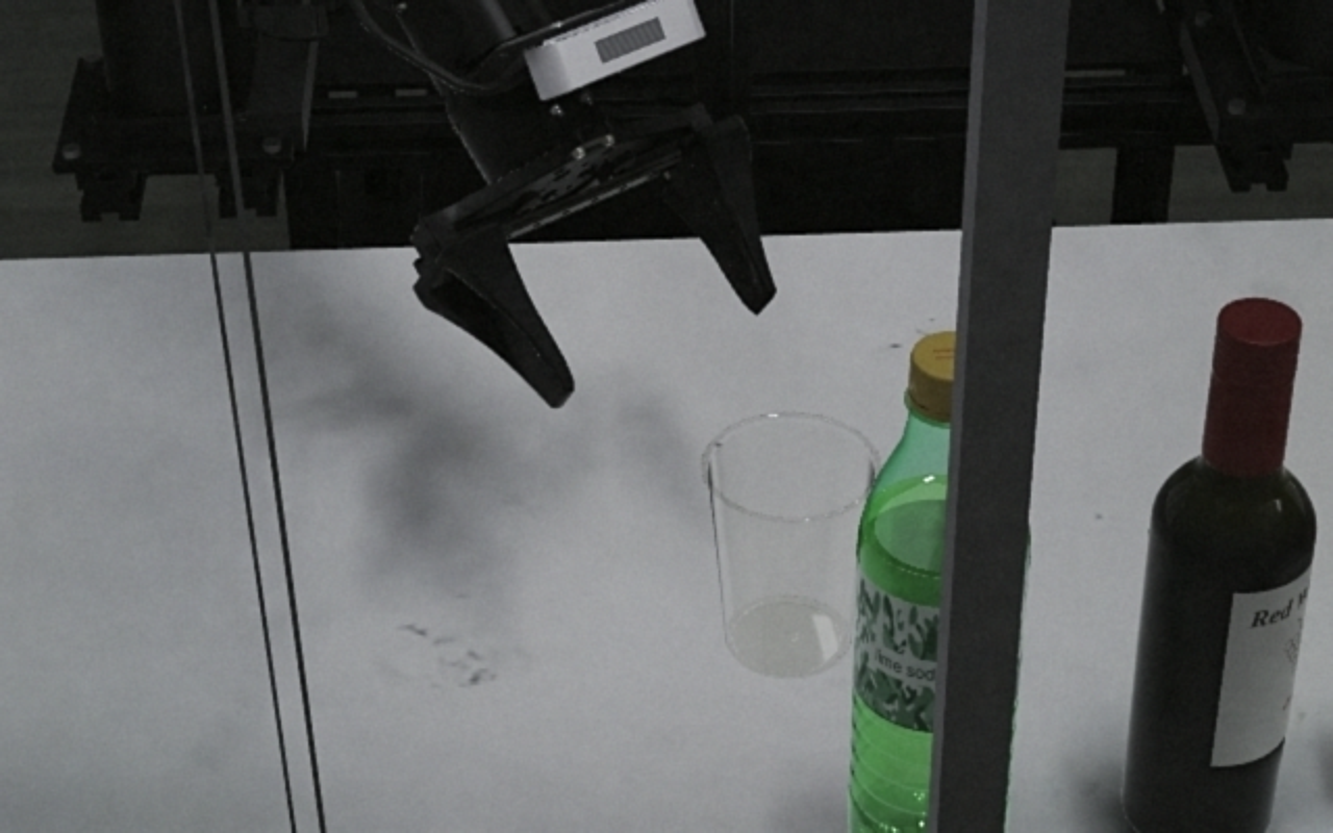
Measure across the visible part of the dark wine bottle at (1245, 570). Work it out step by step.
Physical size ≈ 5.9 cm
Edge pixels: (1145, 559), (1310, 577)
Apparent size = √((1310 − 1145)² + (577 − 559)²) = 166 px
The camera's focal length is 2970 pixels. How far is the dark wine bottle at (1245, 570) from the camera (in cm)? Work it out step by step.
Distance from the camera = focal length × physical size / apparent size = 2970 × 5.9 / 166 = 105.6 cm
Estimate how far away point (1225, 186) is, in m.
2.961
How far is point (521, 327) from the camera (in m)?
1.201
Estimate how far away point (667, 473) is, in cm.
135.8
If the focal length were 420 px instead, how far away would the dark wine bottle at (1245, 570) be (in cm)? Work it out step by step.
Distance from the camera = focal length × physical size / apparent size = 420 × 5.9 / 166 = 14.9 cm
